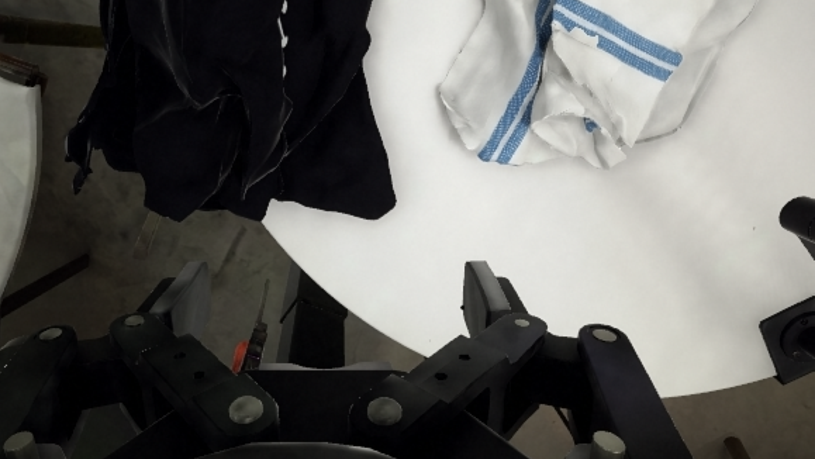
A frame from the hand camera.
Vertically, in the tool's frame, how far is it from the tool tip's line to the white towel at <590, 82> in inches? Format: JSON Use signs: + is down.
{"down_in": -1.0}
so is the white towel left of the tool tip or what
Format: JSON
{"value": false}
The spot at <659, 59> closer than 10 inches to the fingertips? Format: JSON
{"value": false}
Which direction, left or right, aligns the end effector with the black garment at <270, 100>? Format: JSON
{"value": "left"}
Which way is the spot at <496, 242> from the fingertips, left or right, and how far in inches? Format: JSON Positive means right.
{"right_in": 5.3}
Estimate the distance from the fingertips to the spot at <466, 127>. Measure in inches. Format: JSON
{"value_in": 13.0}
